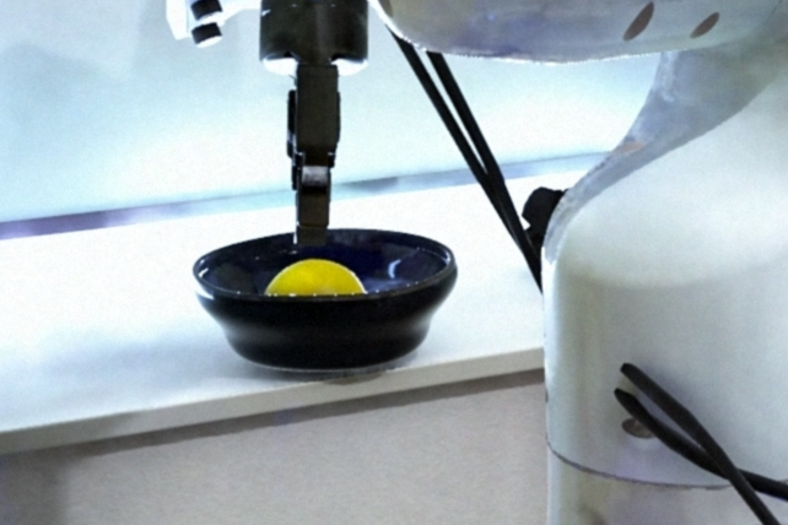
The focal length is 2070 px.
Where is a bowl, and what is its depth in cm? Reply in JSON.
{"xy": [284, 326], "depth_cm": 135.4}
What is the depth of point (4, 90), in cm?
166.4
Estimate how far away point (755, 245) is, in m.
0.653
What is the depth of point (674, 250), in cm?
65.8
